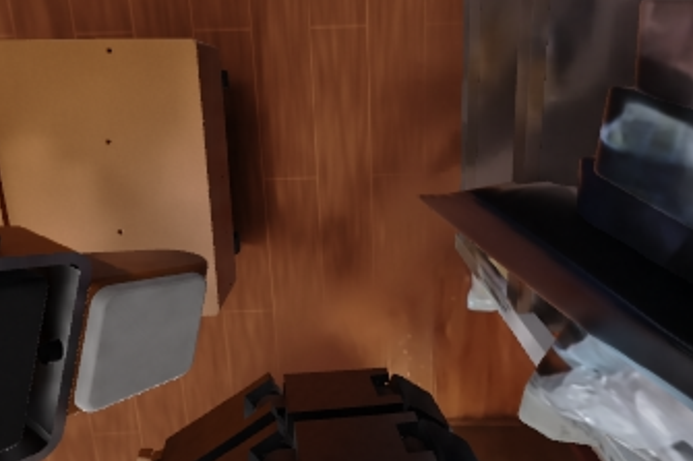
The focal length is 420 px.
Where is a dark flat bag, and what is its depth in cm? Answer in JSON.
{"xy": [650, 325], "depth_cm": 35.1}
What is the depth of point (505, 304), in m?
0.844
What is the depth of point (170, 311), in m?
0.086
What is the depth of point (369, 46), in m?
1.112
